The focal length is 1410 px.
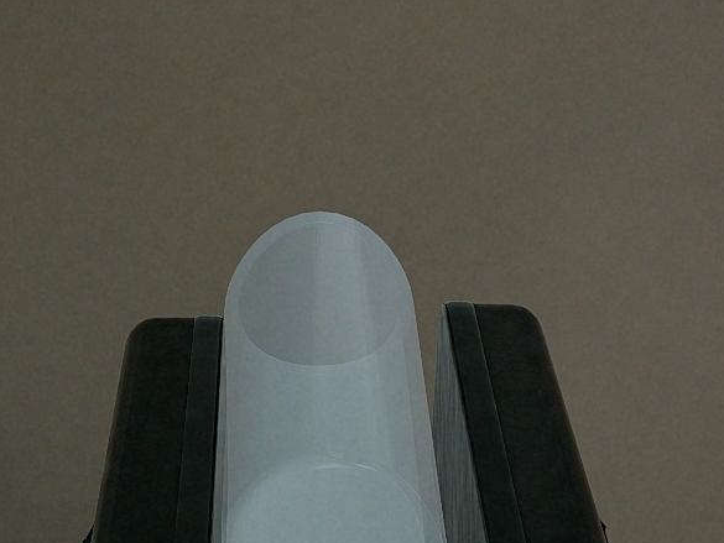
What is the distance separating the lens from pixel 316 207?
0.27 meters

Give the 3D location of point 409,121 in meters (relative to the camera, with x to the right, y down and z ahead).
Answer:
(0.009, -0.029, 0.272)

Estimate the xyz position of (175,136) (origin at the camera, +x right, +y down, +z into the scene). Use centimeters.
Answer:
(-3.6, -2.6, 26.7)

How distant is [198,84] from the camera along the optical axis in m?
0.27

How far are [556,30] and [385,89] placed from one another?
3.6 centimetres

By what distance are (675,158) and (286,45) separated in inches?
3.09

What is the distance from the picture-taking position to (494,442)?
0.08m

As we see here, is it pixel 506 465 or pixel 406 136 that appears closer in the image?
pixel 506 465

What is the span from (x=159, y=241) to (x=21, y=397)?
39 millimetres

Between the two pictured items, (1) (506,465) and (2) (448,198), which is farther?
(2) (448,198)

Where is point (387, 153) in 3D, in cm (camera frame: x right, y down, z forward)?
(0.5, -2.3, 27.1)

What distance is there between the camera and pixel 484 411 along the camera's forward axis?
8.0 cm

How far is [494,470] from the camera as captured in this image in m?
0.07

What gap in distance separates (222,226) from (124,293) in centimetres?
2.2

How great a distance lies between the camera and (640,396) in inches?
10.71

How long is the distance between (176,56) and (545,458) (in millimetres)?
203

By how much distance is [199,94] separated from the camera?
0.27 metres

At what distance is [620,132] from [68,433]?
12.0cm

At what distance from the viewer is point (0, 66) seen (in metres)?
0.26

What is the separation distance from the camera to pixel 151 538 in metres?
0.07

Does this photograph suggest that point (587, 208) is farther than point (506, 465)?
Yes
